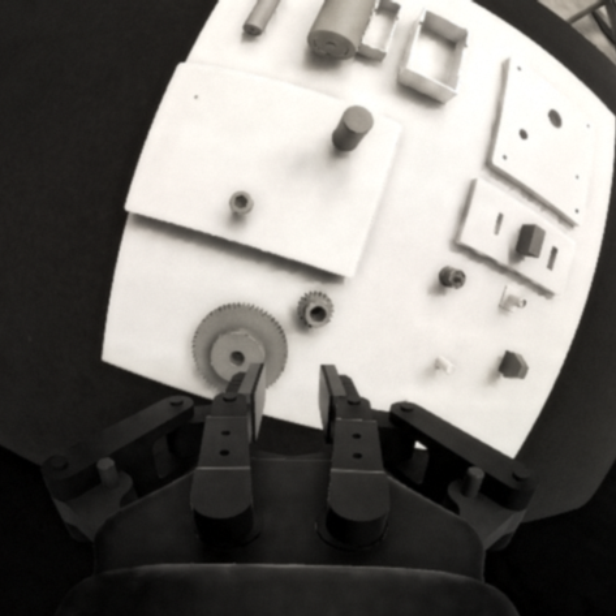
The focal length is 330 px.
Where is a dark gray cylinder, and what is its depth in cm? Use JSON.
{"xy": [356, 117], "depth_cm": 14.0}
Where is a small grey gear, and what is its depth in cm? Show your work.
Pixel: (309, 304)
Opposite edges: (303, 321), (328, 297)
Span in pixels = √((328 − 303)² + (321 − 297)²) = 35 px
True span ≈ 2.2 cm
Distance from the camera = focal length × true span ÷ span in pixels = 330 × 2.2 ÷ 35 = 20.7 cm
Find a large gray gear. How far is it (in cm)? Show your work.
Pixel: (231, 328)
Opposite edges: (194, 349), (287, 343)
Span in pixels = √((287 − 194)² + (349 − 343)²) = 93 px
True span ≈ 6.1 cm
Distance from the camera = focal length × true span ÷ span in pixels = 330 × 6.1 ÷ 93 = 21.6 cm
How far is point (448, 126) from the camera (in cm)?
18.7
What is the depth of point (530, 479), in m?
0.062
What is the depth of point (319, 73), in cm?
17.6
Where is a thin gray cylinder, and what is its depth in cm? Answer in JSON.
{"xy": [258, 14], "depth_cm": 15.0}
